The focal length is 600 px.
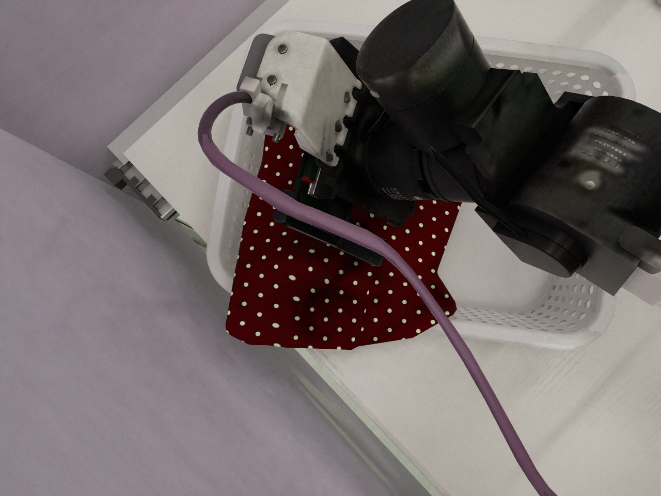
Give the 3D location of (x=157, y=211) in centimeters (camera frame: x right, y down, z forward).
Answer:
(-19.2, -4.0, 67.1)

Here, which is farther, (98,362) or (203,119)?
(98,362)

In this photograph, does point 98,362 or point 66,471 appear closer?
point 66,471

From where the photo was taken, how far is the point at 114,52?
0.575 meters

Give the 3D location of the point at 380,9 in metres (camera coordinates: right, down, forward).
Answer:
(0.056, -0.267, 0.676)

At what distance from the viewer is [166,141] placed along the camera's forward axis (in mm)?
675

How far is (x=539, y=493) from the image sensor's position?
249 mm

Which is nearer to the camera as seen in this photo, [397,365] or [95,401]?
[95,401]

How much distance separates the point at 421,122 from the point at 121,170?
48.5 centimetres

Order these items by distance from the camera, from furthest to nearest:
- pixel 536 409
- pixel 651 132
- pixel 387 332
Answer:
1. pixel 536 409
2. pixel 387 332
3. pixel 651 132

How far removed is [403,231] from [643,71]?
32.9 cm

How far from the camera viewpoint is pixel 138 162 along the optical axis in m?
0.674

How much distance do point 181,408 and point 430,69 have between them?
241 millimetres

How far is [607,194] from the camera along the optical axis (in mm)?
264

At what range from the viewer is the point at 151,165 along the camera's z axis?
67.2 cm

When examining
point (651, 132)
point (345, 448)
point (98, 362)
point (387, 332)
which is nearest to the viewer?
point (651, 132)

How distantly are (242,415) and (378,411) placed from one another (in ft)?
0.646

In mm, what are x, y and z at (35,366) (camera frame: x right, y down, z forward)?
(-130, 52, 267)

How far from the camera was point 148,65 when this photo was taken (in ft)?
2.059

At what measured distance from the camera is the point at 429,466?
1.951 ft

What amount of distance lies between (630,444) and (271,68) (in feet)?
1.616

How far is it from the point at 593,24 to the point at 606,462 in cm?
45.2

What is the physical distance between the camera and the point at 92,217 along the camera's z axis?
557mm
